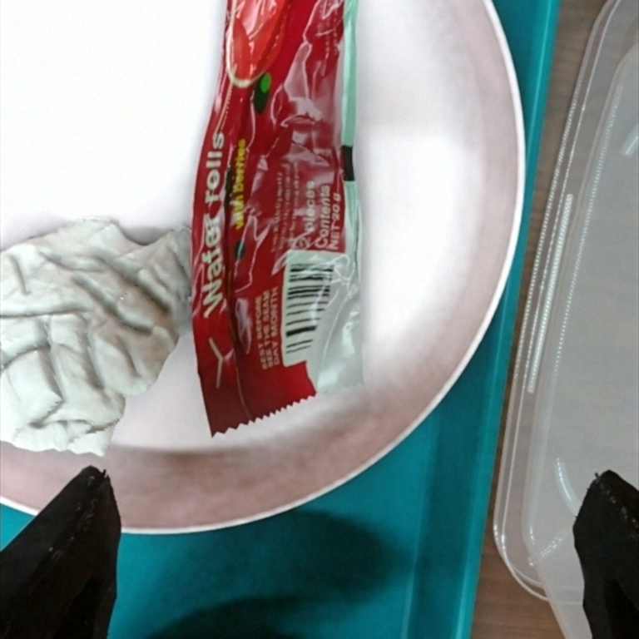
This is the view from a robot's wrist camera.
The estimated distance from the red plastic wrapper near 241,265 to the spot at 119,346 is 3.7 centimetres.
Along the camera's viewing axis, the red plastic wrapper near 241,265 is 19.1 centimetres out.
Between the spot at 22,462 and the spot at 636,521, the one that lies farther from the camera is the spot at 22,462.
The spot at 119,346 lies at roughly 17.9 centimetres from the camera.
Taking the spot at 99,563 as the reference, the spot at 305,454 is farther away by 11.2 centimetres.
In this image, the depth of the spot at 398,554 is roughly 23.3 centimetres.
